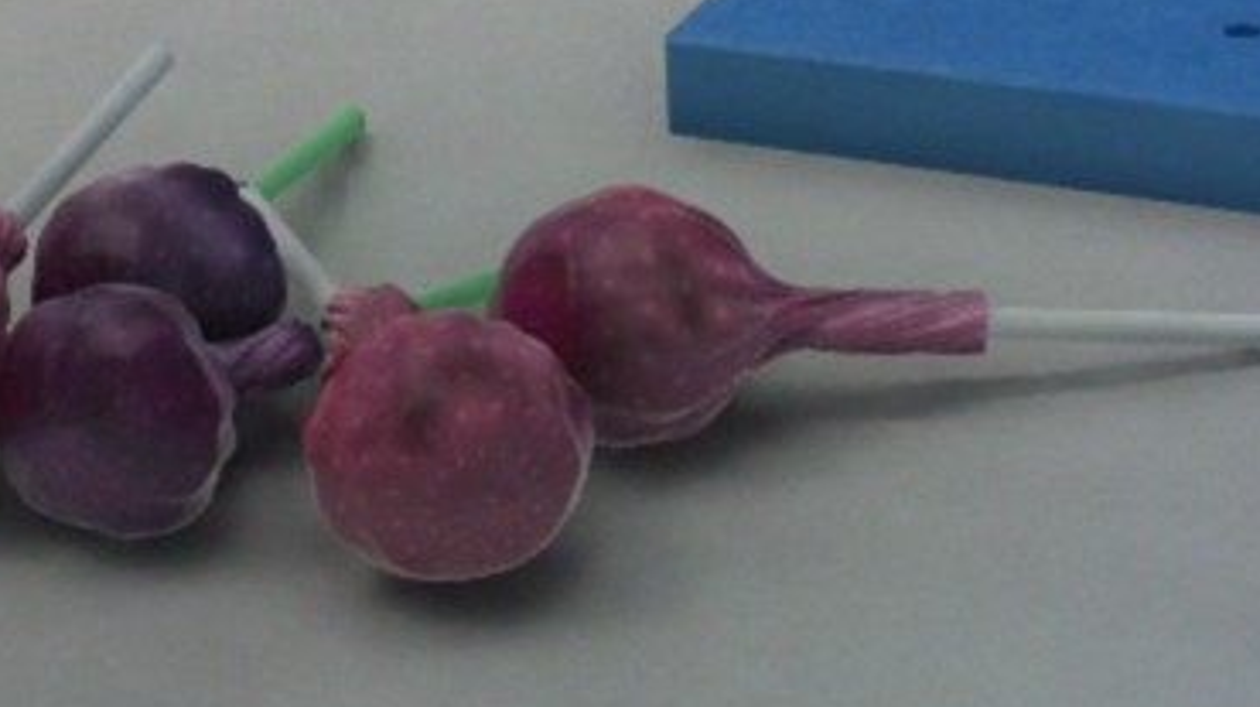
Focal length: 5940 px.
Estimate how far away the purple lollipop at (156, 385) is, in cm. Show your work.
Actual size ≈ 2.4 cm
Edge pixels: (124, 539), (176, 297)
Size in the image = √((176 - 124)² + (539 - 297)²) = 248 px
Depth = focal length · actual size / size in the image = 5940 · 2.4 / 248 = 57.5 cm
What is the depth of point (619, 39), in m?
0.680
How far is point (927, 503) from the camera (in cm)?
57.3
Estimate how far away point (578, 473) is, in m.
0.558
